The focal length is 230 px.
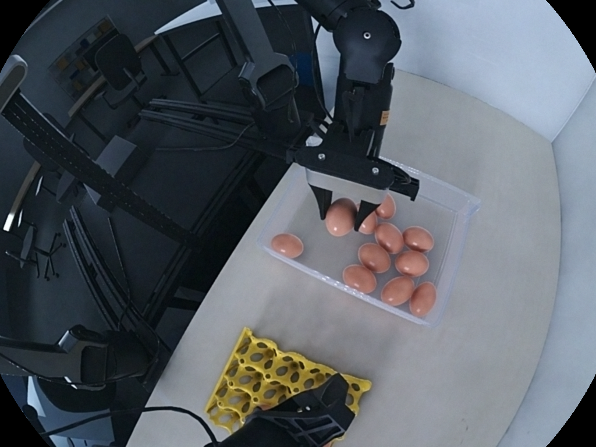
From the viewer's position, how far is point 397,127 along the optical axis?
49.0 centimetres

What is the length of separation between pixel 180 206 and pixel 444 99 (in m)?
0.787

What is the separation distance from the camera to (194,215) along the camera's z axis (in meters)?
0.504

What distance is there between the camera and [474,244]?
353 mm

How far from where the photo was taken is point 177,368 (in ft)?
1.182

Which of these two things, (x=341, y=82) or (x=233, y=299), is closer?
(x=341, y=82)

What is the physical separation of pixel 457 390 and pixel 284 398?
0.308 meters

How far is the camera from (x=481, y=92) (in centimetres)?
46.3

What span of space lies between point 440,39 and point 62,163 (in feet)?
2.774

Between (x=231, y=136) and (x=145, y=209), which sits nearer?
(x=145, y=209)

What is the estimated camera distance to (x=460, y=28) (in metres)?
0.339

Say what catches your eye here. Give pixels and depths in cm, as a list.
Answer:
- brown egg (343, 215): 28.8 cm
- yellow egg tray (265, 351): 34.9 cm

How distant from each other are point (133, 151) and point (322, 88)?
2.616 feet

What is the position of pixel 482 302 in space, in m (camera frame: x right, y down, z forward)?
(0.337, 0.144, 0.309)

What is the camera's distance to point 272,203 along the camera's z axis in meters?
0.467

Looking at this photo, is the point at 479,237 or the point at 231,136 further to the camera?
the point at 231,136

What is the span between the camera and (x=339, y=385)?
7.47 inches

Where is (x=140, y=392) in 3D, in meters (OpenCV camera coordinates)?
(-1.060, 1.138, 0.990)
